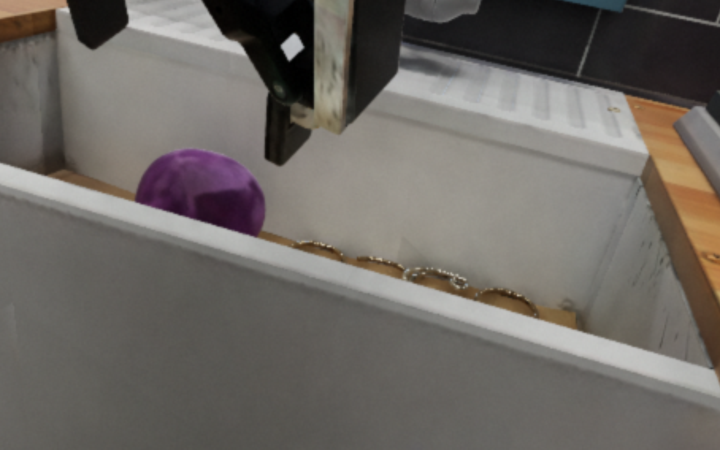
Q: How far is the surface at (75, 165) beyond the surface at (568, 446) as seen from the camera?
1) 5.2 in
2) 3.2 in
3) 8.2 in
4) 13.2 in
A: 3
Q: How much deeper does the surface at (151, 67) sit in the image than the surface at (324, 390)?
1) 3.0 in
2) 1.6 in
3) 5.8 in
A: 3
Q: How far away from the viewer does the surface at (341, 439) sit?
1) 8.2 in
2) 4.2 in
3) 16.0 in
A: 1
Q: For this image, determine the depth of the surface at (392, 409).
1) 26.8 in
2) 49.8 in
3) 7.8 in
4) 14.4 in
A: 3
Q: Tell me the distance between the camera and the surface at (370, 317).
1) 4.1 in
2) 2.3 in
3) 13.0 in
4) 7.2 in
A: 4
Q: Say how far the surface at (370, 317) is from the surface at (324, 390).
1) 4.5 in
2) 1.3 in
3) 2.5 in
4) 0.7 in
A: 2
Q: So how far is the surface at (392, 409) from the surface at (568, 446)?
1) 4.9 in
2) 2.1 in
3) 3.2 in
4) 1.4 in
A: 2
